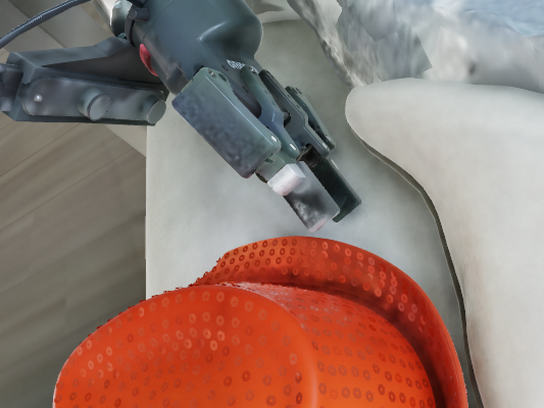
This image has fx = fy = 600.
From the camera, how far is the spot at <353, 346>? Approx. 265 millimetres.
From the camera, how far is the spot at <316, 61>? Approx. 467 millimetres.
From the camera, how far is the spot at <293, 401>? Approx. 244 millimetres.
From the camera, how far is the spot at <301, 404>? Approx. 239 millimetres.
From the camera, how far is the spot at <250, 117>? Approx. 321 millimetres.
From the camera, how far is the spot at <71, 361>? Approx. 329 millimetres.
